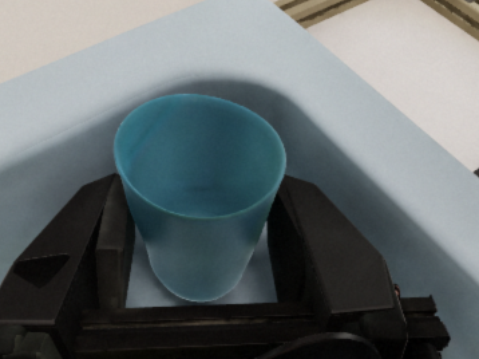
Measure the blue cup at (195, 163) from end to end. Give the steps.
Real span ≈ 4.9 cm
Endpoints: (153, 272), (221, 99)
Span in pixels = √((221 - 153)² + (272 - 99)²) = 186 px
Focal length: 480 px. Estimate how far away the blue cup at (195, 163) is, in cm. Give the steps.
Distance = focal length · real span / span in pixels = 480 · 4.9 / 186 = 12.6 cm
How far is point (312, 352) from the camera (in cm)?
7.7
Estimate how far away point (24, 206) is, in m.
0.122
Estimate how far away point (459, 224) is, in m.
0.101
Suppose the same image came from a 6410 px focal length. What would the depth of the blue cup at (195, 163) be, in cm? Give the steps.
Distance = focal length · real span / span in pixels = 6410 · 4.9 / 186 = 168.9 cm
